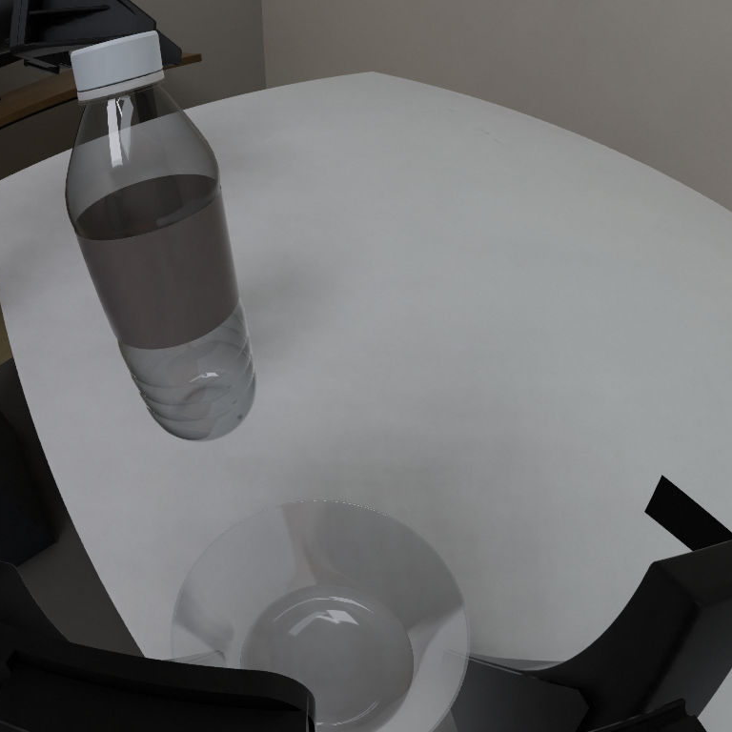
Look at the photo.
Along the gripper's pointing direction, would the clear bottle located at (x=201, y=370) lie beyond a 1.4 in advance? Yes
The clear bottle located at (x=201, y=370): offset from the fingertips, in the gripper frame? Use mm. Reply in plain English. The TCP reaches the clear bottle located at (x=201, y=370) after a tool-frame translation of 51 mm left, 87 mm up and 65 mm forward.
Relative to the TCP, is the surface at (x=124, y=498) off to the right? No
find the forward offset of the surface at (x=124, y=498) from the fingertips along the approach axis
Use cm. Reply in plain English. Counting only the direction the gripper points, the surface at (x=124, y=498) is ahead of the jaw tips by 6.9 cm.
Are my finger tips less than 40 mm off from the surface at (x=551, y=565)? No
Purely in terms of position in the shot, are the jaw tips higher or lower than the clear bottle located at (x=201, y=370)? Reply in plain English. In the shot, the jaw tips appear lower than the clear bottle located at (x=201, y=370).
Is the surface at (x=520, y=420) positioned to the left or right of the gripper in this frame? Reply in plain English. In the photo, the surface at (x=520, y=420) is found to the right of the gripper.
